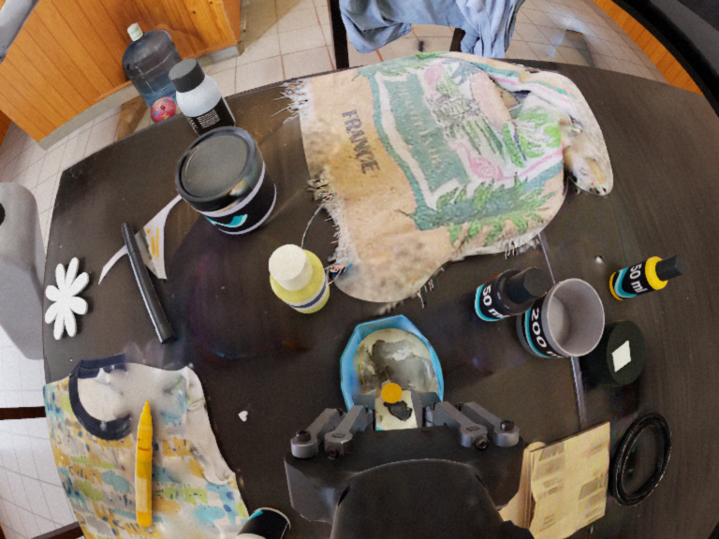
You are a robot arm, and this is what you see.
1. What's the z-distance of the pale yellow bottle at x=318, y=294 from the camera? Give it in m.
0.21 meters.
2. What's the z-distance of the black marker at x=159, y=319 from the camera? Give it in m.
0.25 meters.
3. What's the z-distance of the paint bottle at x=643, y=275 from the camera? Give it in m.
0.22 meters.
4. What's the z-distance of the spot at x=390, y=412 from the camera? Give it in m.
0.24 meters.
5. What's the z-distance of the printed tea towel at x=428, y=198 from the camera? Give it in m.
0.29 meters.
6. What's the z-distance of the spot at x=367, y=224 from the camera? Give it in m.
0.28 meters.
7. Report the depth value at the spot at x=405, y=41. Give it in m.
1.46 meters.
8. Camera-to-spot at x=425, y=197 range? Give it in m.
0.29 meters.
